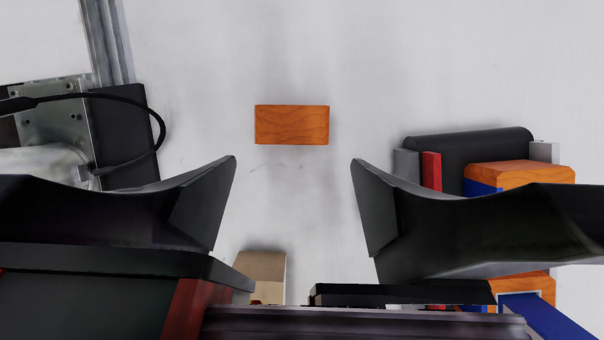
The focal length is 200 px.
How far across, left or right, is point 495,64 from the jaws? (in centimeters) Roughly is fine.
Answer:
Probably 21 cm right.
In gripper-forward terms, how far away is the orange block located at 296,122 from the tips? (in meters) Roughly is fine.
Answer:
Estimated 0.03 m.
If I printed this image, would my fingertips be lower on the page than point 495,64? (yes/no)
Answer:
Yes.
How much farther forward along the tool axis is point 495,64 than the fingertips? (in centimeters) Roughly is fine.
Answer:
12 cm ahead.
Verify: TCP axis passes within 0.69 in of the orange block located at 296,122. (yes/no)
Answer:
Yes
